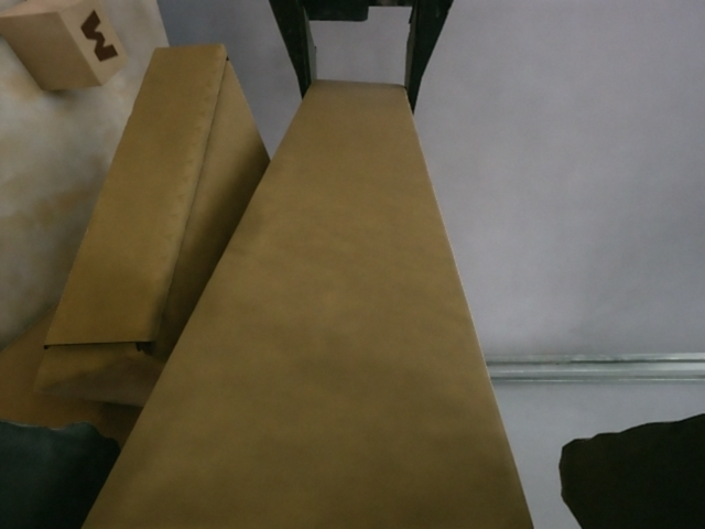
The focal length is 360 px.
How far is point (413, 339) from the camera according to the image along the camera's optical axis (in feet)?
0.242

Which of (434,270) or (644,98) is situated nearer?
(434,270)

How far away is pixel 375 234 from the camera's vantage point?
0.103 meters

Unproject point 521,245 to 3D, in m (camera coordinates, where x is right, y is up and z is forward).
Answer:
(0.201, 0.023, 0.425)

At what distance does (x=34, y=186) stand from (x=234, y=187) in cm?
9.3

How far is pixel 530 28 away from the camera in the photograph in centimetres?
31.6

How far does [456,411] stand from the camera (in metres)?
0.062

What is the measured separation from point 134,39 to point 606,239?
48.9 cm

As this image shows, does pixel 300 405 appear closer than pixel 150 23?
Yes

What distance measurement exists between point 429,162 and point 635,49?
20.0 centimetres

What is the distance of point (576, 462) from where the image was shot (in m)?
0.068

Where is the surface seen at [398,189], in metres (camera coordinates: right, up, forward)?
(0.016, 0.026, 0.125)

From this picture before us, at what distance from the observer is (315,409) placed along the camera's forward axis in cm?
6.1

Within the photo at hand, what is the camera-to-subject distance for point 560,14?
1.016 feet

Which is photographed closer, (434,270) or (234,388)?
(234,388)

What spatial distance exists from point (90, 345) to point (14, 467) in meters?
0.055

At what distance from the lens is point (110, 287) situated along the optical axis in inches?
4.13

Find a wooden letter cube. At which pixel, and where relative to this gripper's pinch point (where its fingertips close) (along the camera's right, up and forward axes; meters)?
[56,38], offset (-0.123, 0.130, 0.079)
